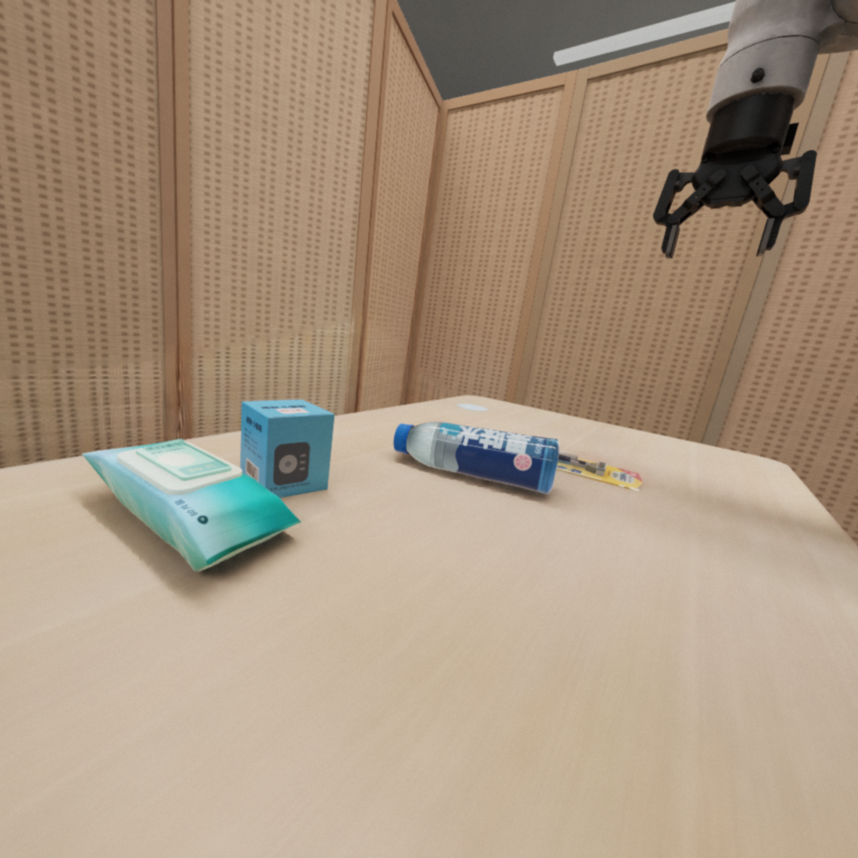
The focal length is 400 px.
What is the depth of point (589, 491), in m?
0.517
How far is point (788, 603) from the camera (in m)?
0.320
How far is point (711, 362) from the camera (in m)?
1.133
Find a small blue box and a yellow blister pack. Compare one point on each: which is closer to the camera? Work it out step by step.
Small blue box: at (282, 428), depth: about 37.8 cm
Yellow blister pack: at (611, 476), depth: about 57.8 cm
Depths: 37.8 < 57.8
Closer to the camera: small blue box
